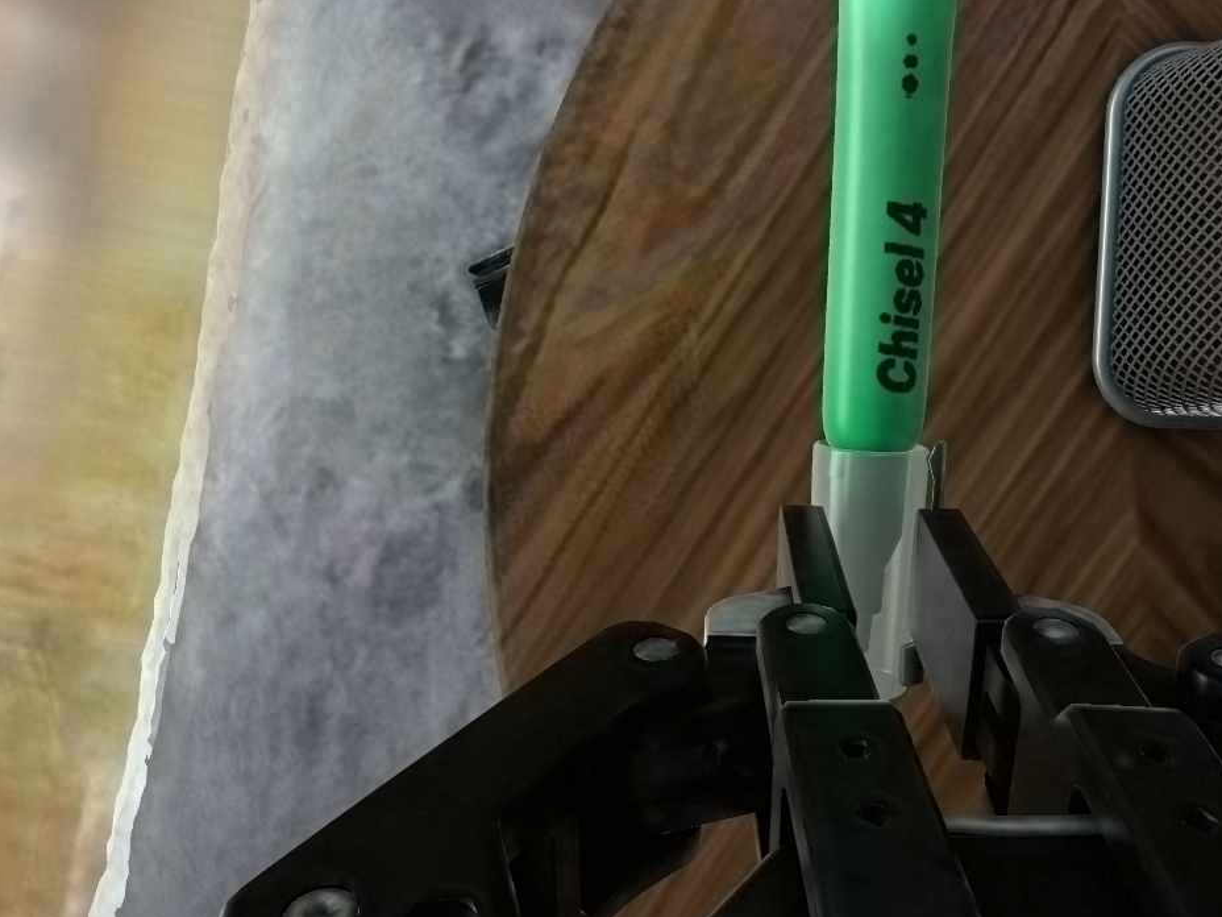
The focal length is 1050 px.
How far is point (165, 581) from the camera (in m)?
0.854
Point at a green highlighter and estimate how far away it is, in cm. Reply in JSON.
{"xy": [882, 160], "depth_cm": 15.7}
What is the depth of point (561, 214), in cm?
28.1
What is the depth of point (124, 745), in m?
1.279
